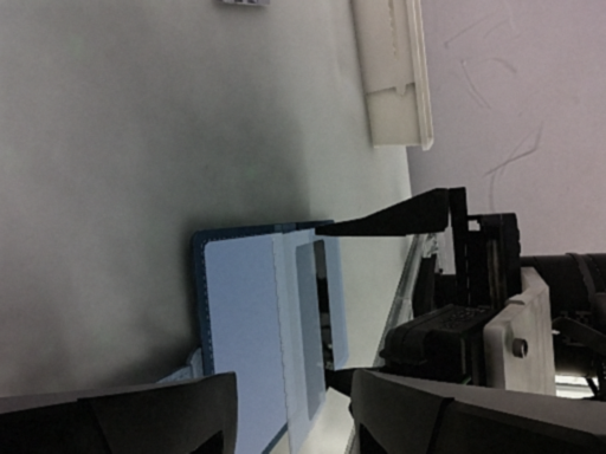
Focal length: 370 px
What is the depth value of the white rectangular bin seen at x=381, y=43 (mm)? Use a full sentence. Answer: The depth of the white rectangular bin seen at x=381, y=43 is 389 mm.
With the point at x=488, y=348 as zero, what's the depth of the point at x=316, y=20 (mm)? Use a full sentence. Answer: Along the optical axis, the point at x=316, y=20 is offset behind the point at x=488, y=348 by 177 mm.
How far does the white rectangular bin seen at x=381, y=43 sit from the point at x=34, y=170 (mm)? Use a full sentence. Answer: From the point at x=34, y=170 to the white rectangular bin seen at x=381, y=43 it is 377 mm.
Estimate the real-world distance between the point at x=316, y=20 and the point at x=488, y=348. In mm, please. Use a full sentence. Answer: The segment joining the point at x=316, y=20 and the point at x=488, y=348 has a length of 267 mm.
